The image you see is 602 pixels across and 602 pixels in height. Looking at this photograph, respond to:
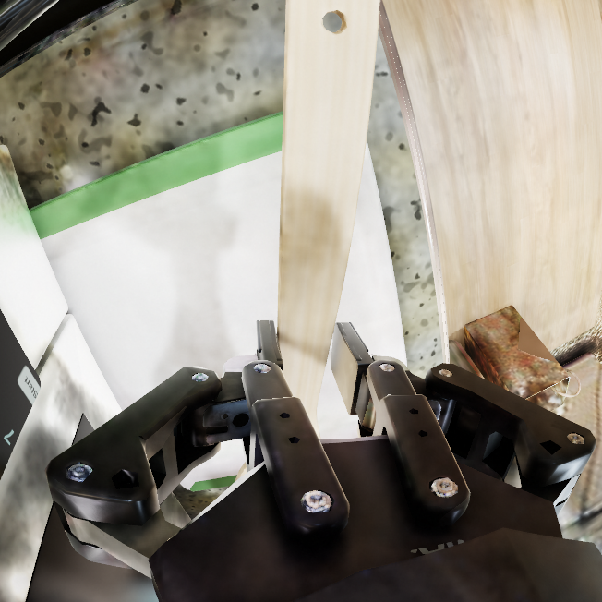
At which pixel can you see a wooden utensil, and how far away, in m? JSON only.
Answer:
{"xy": [335, 160], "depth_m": 0.120}

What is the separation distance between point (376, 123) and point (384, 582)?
19.2 centimetres

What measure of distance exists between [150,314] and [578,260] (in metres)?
1.714

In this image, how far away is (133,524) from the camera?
69 mm

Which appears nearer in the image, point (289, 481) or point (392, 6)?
point (289, 481)

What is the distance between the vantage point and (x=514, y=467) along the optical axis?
9.5 centimetres

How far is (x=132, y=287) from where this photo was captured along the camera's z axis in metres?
0.209

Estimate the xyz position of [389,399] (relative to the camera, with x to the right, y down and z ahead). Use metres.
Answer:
(0.023, 0.026, 0.103)

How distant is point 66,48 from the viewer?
0.140 m

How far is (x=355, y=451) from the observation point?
93 millimetres

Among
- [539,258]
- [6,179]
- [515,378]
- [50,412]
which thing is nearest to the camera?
[6,179]

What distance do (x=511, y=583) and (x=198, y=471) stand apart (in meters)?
0.322

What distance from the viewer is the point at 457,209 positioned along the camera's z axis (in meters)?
1.191

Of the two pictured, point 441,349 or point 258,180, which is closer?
point 258,180

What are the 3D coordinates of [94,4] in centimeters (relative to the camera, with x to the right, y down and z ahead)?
(-11.2, -16.2, 16.1)

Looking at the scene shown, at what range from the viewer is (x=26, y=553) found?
121 mm

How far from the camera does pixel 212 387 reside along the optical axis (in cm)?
11.0

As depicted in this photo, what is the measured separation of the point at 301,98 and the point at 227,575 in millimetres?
115
